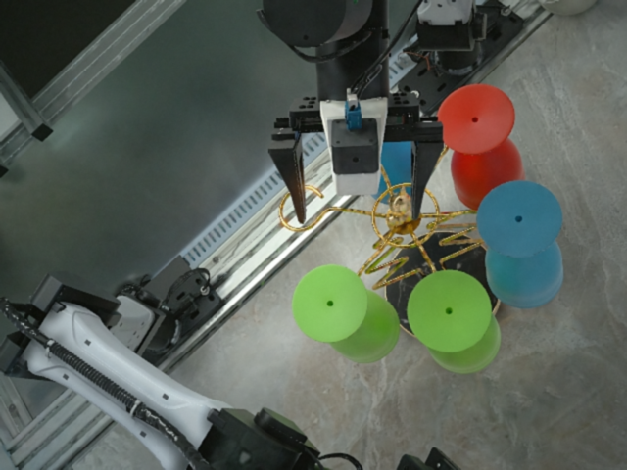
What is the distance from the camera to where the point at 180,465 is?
52.5 cm

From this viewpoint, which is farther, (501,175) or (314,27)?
(501,175)

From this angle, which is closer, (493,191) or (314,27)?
(314,27)

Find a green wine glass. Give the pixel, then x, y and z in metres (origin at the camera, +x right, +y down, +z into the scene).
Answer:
[327, 317], at (0.014, 0.079, 0.655)

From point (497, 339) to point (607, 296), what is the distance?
239 mm

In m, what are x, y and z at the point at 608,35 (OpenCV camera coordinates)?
(0.421, -0.284, 0.980)

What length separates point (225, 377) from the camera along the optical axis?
998 millimetres

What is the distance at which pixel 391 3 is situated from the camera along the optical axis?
1.11m

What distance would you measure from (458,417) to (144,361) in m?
0.46

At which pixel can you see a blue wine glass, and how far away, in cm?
(522, 242), 61.8 cm

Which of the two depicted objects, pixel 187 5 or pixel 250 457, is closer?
pixel 250 457

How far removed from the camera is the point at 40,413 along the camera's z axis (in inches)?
42.39

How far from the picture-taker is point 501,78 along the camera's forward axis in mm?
1011

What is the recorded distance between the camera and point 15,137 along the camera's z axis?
1.28 meters

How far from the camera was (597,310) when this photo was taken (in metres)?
0.87

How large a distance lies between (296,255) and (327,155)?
0.16 metres

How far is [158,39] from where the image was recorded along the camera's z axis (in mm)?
1239

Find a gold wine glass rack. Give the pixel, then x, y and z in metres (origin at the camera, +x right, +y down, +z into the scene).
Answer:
[451,252], at (0.186, 0.023, 0.932)

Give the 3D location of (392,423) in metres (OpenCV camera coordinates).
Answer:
(0.104, 0.248, 0.906)

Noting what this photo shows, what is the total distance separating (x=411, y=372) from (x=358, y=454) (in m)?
0.13
